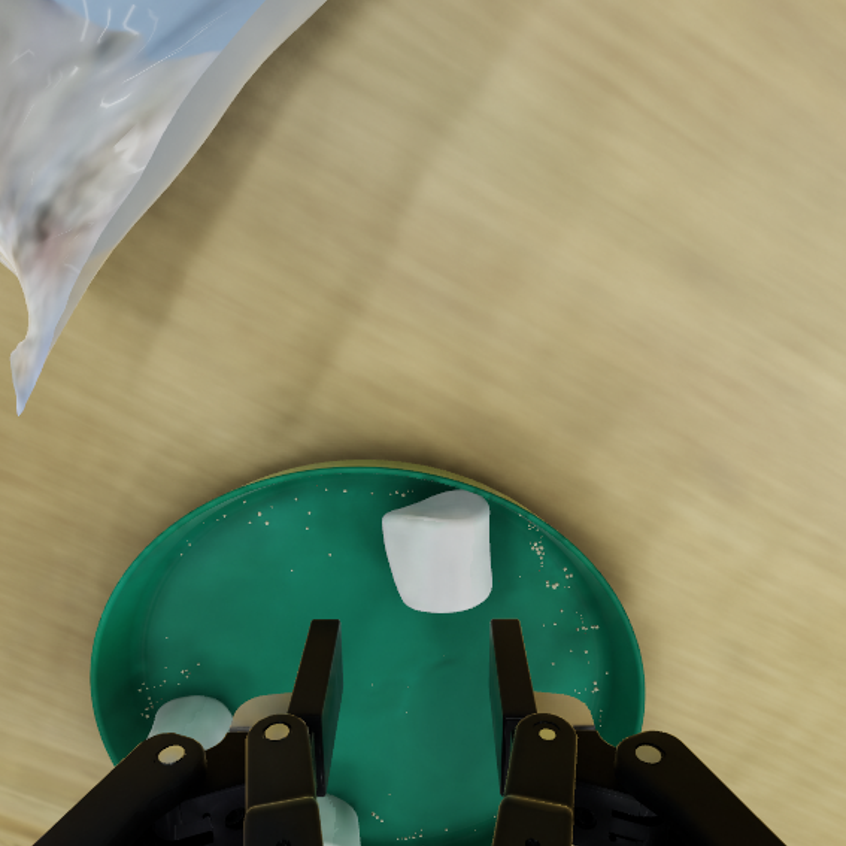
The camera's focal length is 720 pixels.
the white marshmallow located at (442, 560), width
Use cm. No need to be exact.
Around 3 cm

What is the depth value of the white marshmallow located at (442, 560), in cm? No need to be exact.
Around 20 cm

